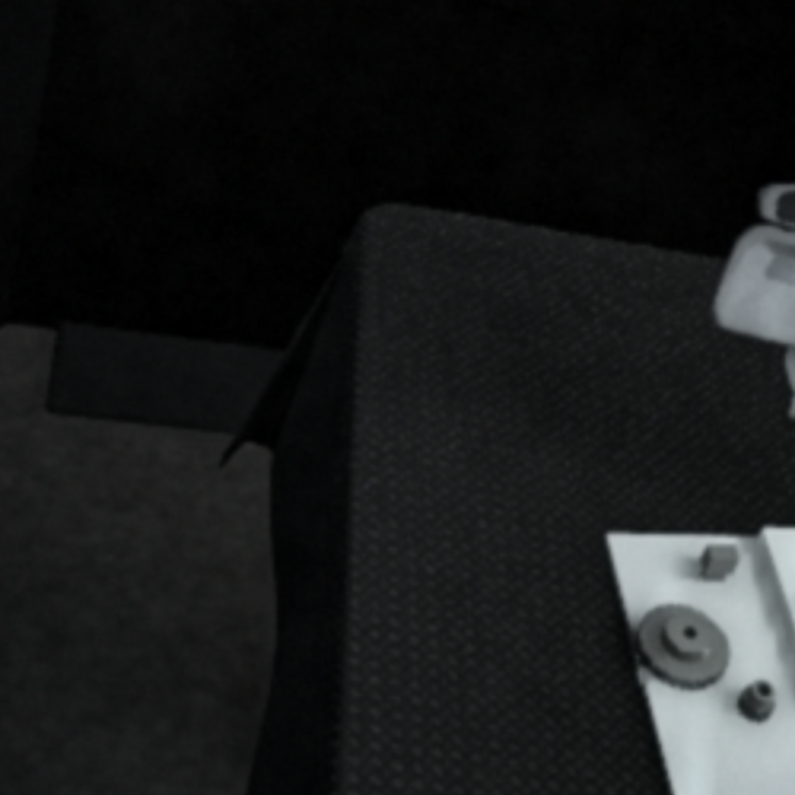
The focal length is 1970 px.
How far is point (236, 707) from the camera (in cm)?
209.6
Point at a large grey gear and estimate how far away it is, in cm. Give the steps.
Pixel: (666, 650)
Edges: (647, 613), (715, 681)
Size in the image = √((715 − 647)² + (681 − 613)²) = 96 px
Real size ≈ 6.2 cm
Depth = focal length × real size / size in the image = 1970 × 6.2 / 96 = 127.2 cm
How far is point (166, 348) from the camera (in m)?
2.441
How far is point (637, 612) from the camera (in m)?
1.303
